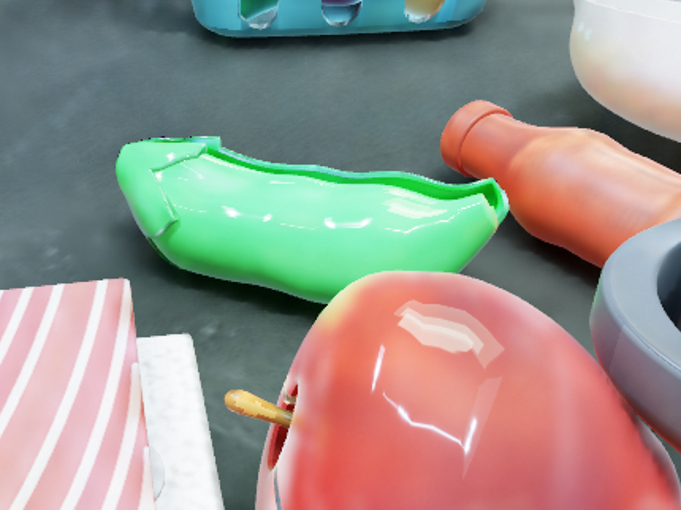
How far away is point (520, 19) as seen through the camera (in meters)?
0.384

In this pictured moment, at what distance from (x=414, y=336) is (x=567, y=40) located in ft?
0.919

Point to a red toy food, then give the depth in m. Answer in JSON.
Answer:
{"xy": [453, 420], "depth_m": 0.104}

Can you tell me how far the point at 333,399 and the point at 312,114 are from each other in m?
0.199

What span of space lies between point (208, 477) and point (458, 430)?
0.148ft

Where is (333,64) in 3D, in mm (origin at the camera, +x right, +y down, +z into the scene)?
(-4, -71, 336)

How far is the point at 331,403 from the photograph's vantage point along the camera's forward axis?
0.109 meters

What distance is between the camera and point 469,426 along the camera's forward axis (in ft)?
0.342

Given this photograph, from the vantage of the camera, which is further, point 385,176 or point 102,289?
point 385,176

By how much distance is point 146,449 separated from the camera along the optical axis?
0.119m

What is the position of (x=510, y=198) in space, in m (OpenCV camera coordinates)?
(0.040, -0.014, 0.227)

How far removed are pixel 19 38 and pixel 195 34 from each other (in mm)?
73

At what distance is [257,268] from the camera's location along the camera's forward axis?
195 millimetres

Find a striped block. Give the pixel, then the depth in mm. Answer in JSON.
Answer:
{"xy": [67, 388], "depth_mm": 128}

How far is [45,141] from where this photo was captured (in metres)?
0.273

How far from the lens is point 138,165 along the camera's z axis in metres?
0.205

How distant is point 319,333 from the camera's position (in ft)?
0.402

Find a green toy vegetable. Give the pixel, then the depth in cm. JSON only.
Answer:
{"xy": [238, 206], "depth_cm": 19.6}
